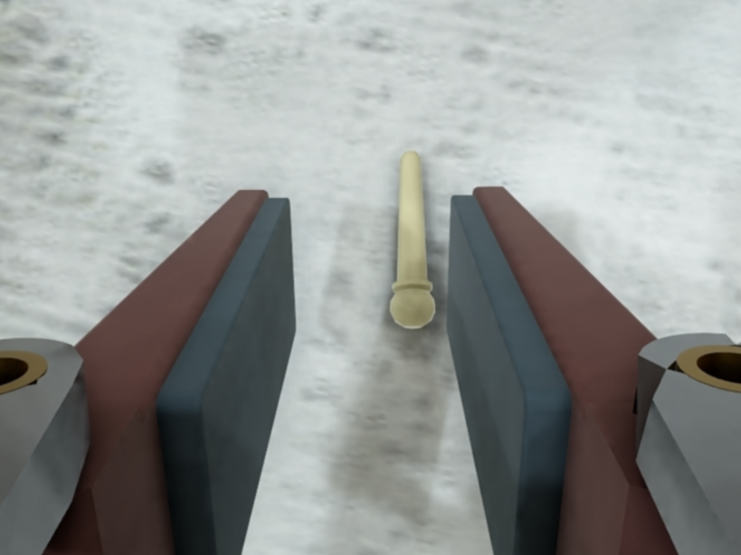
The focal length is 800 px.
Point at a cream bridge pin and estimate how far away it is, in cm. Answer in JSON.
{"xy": [417, 313], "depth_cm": 12.7}
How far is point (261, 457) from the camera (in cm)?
8.0
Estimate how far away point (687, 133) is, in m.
0.135
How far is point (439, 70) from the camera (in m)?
0.138
